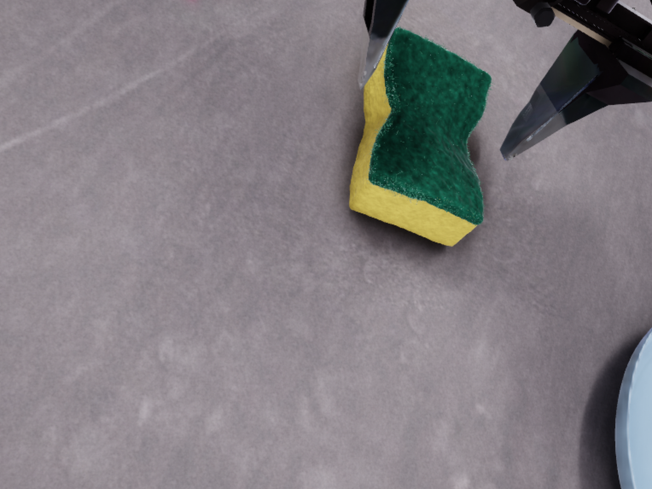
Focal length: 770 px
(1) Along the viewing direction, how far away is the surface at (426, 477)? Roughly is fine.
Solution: 0.36 metres
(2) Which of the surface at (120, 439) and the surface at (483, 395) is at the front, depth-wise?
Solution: the surface at (120, 439)
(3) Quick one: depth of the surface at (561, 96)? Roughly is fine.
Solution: 0.40 metres
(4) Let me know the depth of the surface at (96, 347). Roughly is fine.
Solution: 0.31 metres
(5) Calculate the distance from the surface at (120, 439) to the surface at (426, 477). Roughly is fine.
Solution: 0.14 metres
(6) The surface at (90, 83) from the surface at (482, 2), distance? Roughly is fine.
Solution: 0.26 metres
